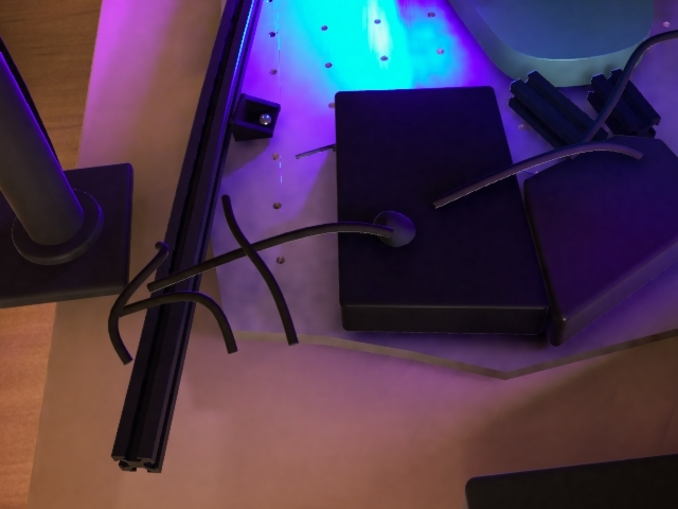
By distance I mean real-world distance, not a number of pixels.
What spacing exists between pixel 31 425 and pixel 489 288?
1.035 m

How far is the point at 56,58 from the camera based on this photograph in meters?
1.734

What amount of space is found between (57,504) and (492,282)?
0.814ft

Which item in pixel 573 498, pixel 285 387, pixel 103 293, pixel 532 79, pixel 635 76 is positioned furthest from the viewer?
pixel 635 76

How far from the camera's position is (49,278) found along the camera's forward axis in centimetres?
48.0

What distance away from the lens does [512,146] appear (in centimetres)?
52.3

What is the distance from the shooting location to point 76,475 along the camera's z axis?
42.8 cm

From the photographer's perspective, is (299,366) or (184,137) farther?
(184,137)

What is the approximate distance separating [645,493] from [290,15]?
43.4cm

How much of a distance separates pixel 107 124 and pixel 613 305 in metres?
0.356

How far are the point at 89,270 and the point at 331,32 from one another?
0.252m

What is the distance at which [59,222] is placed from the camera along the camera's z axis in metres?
0.474

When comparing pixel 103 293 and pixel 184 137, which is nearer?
pixel 103 293

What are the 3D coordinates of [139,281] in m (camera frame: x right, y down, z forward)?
(-0.102, 0.014, 0.422)

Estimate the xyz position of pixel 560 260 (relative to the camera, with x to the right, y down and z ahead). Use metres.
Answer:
(0.114, 0.003, 0.426)

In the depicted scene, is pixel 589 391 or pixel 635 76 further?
pixel 635 76

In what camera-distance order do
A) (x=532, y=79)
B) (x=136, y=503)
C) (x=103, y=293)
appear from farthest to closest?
(x=532, y=79) > (x=103, y=293) > (x=136, y=503)

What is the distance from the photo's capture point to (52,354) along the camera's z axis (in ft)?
1.547

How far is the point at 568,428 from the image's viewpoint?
0.423 meters

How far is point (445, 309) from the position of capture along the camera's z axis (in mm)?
420

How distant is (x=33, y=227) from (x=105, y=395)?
0.105 metres

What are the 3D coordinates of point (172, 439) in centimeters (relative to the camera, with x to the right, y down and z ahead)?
(-8.8, 9.7, 43.6)

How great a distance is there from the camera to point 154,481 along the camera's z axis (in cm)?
42.3
